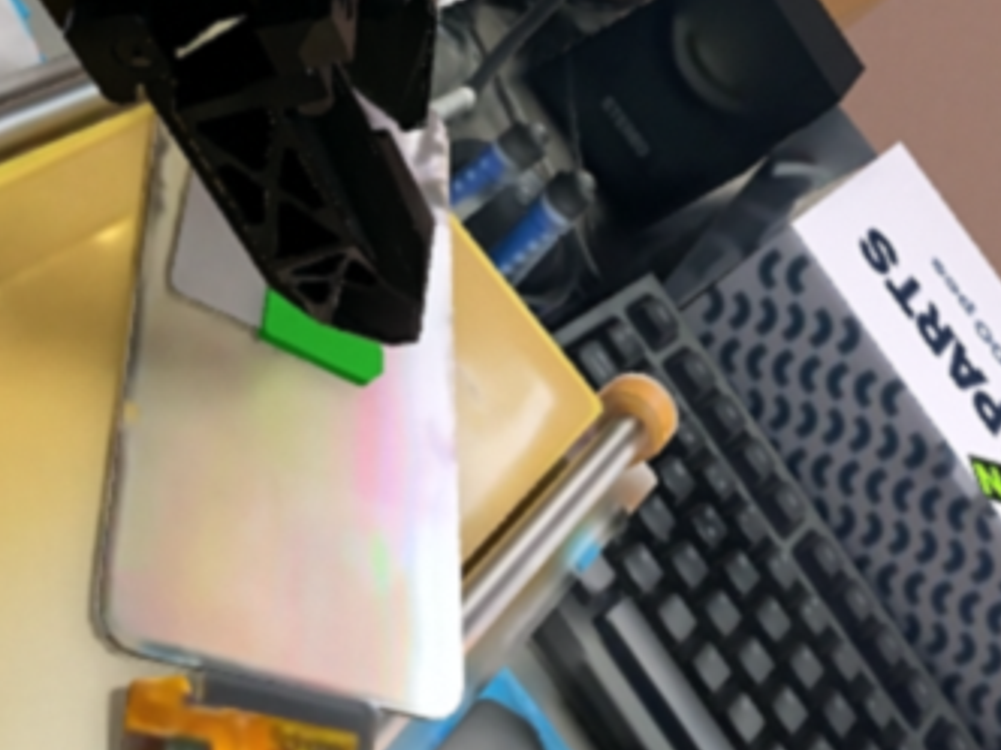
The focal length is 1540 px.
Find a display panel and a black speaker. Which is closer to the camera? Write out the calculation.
Display panel: at (242, 564), depth ≈ 26.7 cm
Black speaker: at (694, 85), depth ≈ 62.6 cm
Depths: 26.7 < 62.6
Closer: display panel
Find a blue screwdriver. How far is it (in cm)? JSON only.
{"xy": [541, 230], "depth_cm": 43.4}
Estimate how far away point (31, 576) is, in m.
0.241
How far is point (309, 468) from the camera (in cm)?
28.8
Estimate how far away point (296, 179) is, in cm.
23.4
